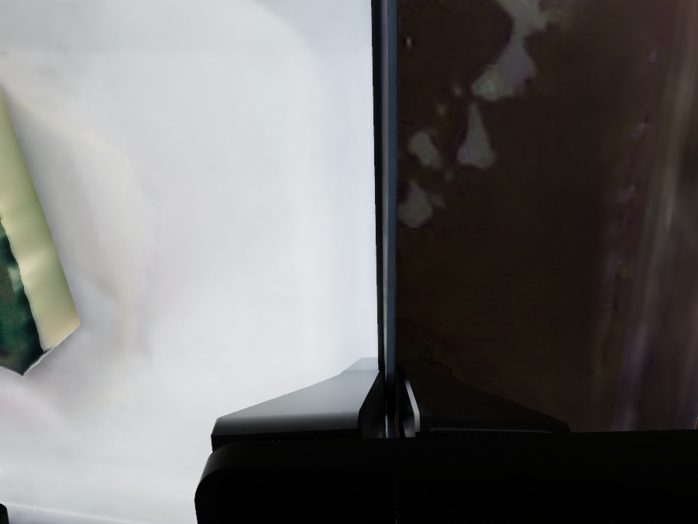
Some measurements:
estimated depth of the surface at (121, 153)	0.173m.
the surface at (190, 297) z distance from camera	0.186m.
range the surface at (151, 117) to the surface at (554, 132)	0.091m.
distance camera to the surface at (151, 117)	0.167m.
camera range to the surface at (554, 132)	0.170m.
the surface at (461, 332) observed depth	0.203m.
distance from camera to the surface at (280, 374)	0.189m.
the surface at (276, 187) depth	0.167m.
